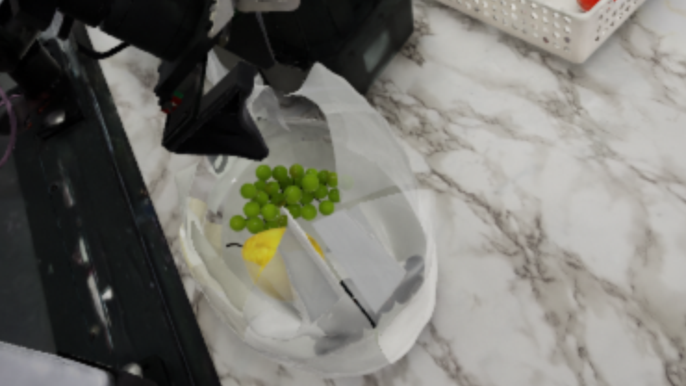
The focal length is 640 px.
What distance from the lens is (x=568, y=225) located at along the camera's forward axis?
63.8 cm

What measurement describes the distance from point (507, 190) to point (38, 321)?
54.4cm

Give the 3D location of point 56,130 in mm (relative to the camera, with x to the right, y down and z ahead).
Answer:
(-405, -88, 911)

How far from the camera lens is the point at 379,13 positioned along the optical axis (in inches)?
28.69

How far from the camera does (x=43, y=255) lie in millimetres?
789

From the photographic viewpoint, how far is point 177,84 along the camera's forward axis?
468mm

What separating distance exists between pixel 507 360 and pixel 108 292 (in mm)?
445

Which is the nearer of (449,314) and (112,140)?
(449,314)

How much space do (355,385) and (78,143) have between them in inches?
21.10

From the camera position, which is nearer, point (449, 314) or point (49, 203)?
point (449, 314)

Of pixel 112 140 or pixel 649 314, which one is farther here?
pixel 112 140

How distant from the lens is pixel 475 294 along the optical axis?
62.3cm

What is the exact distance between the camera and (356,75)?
2.510 ft

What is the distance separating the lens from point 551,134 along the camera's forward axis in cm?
70.4

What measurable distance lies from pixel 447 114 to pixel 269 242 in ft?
0.892

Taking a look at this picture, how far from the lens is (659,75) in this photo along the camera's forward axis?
28.03 inches

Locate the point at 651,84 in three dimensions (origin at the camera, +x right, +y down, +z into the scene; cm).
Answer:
(34.2, -12.0, 70.8)
